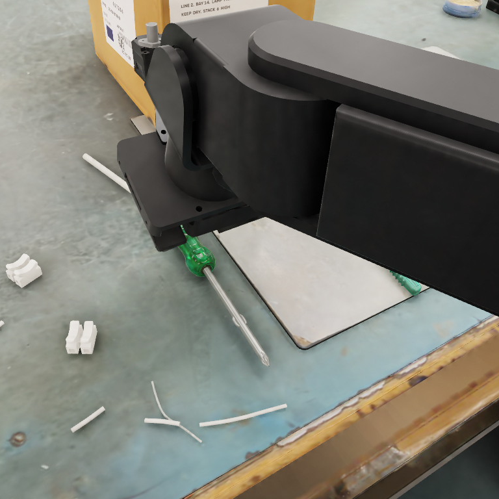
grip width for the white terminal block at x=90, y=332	0.020 m
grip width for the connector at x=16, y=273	0.025 m
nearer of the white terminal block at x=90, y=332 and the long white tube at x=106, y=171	the white terminal block
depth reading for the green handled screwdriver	0.434 m
